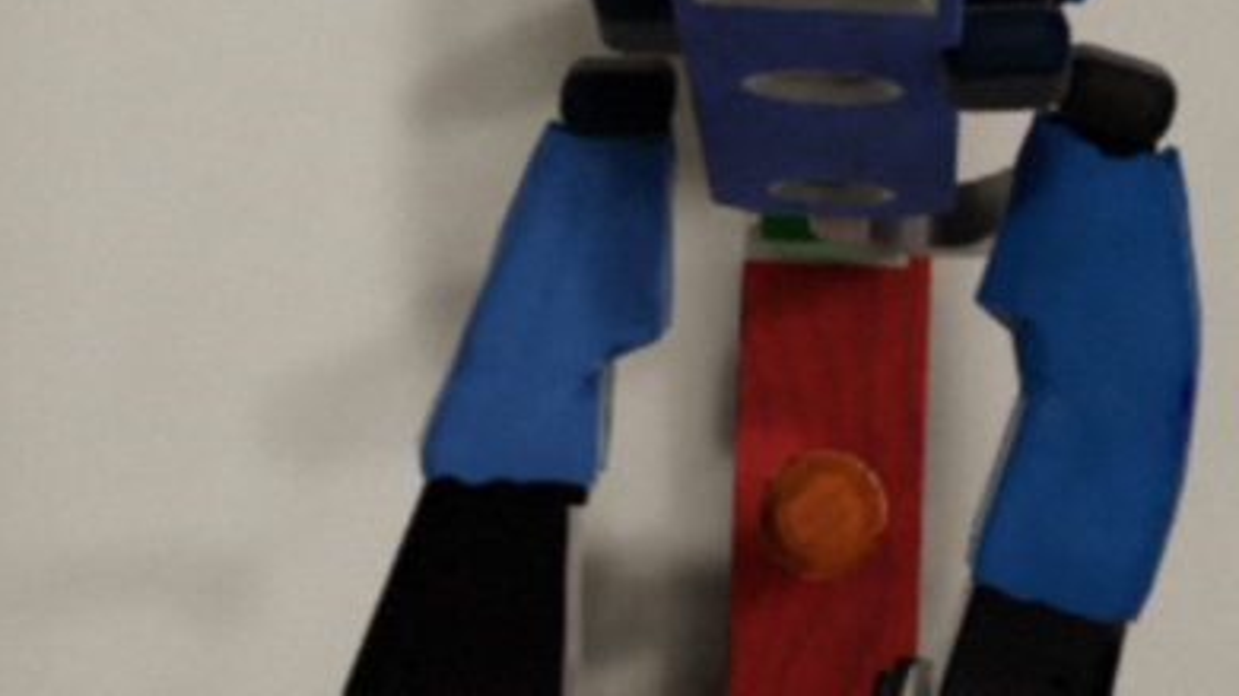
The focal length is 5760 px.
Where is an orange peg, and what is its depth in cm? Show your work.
Location: (811, 522)
Edges: (756, 514), (886, 514)
Size in pixels = 886 - 756 = 130 px
True size ≈ 1.5 cm
Distance from the camera = focal length · true size / size in pixels = 5760 · 1.5 / 130 = 66.5 cm
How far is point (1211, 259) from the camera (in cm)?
74.5
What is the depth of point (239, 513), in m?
0.754
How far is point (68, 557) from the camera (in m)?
0.756
